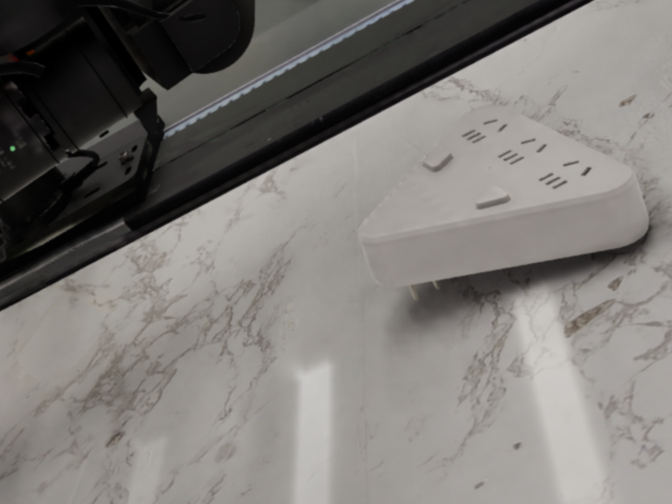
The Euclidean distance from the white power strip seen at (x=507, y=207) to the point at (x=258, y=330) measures 7 inches.
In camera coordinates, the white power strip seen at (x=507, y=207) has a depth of 21 inches.
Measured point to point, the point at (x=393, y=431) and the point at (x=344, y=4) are 21 inches apart.
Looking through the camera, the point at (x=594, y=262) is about 21 inches away.
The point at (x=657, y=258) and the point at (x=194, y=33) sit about 10 inches from each other.
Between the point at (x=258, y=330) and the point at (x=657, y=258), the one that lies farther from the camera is the point at (x=258, y=330).
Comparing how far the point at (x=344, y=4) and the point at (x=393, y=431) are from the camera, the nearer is the point at (x=393, y=431).
